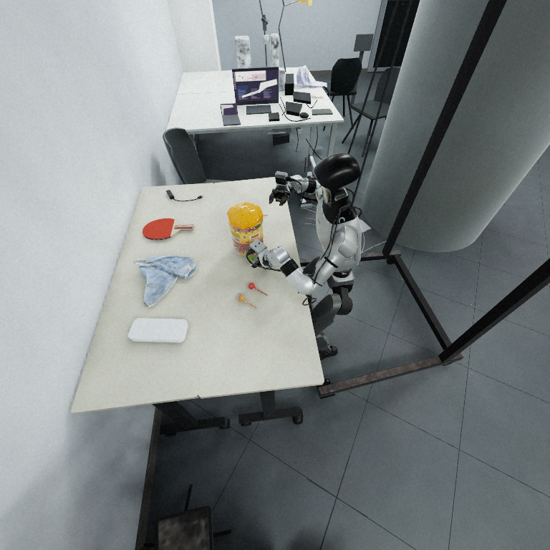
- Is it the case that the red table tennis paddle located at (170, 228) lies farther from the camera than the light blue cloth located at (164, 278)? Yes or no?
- Yes.
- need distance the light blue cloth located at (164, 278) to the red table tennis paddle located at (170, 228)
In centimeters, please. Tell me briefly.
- I'd say 32.2 cm.
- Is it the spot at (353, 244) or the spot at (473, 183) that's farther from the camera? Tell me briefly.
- The spot at (473, 183) is the farther one.
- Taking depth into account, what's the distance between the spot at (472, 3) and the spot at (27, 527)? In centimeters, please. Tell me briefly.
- It's about 259.6 cm.
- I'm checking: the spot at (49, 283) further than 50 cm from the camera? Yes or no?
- Yes.
